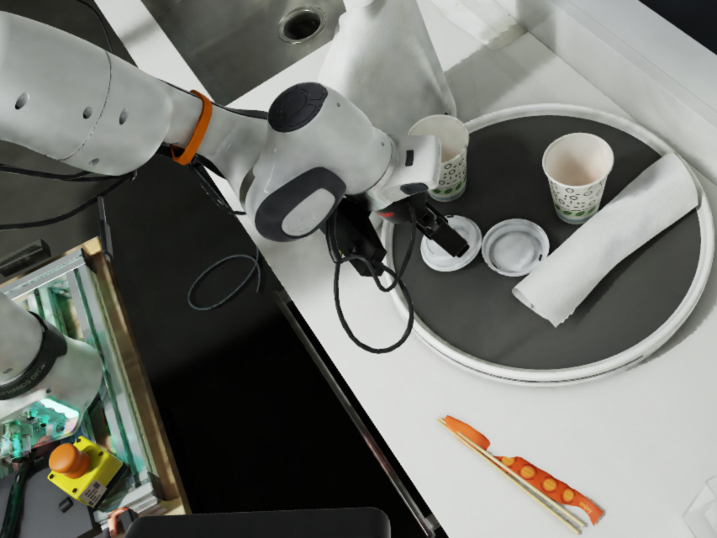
The distance from the camera to the orange utensil packet at x=521, y=466 is 36.8 inches.
From the viewpoint of this photo, the white cup lid at x=523, y=247 is 41.8 inches away.
The clear box at x=709, y=520 lies at roughly 30.6 inches from the camera.
